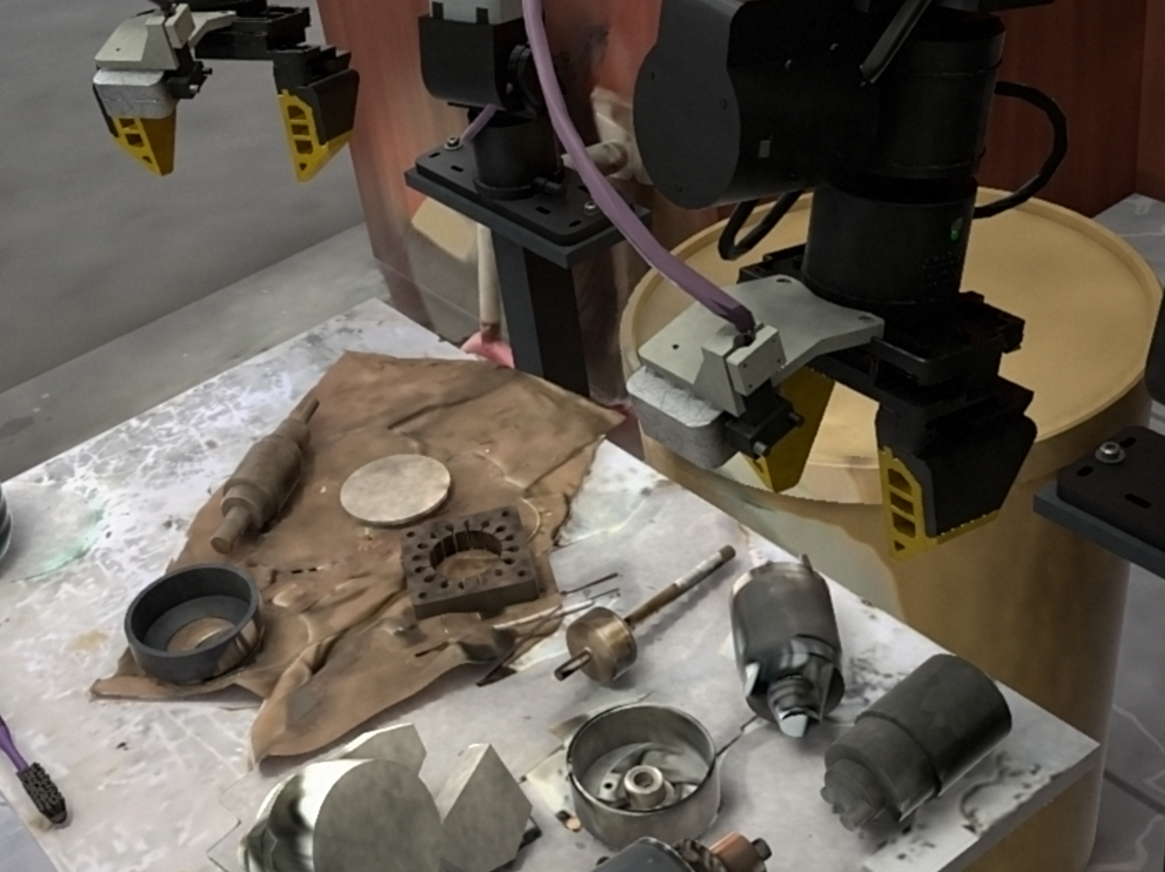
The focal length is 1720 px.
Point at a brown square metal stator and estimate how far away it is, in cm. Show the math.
Location: (502, 522)
Edge pixels: (407, 578), (529, 551)
Span in pixels = √((529 − 407)² + (578 − 551)²) = 125 px
Physical span ≈ 6.8 cm
Distance = focal length × physical span / span in pixels = 1720 × 6.8 / 125 = 93.6 cm
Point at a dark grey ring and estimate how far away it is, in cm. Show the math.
Location: (204, 664)
Edge pixels: (129, 646), (261, 602)
Span in pixels = √((261 − 129)² + (646 − 602)²) = 139 px
Physical span ≈ 7.3 cm
Distance = focal length × physical span / span in pixels = 1720 × 7.3 / 139 = 90.3 cm
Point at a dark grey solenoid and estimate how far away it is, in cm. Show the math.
Location: (971, 708)
Edge pixels: (836, 805), (991, 679)
Span in pixels = √((991 − 836)² + (805 − 679)²) = 200 px
Physical span ≈ 8.9 cm
Distance = focal length × physical span / span in pixels = 1720 × 8.9 / 200 = 76.5 cm
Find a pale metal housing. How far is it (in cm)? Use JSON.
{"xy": [348, 834], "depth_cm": 72.6}
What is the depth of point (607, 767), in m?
0.821
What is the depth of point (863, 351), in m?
0.609
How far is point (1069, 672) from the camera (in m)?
1.125
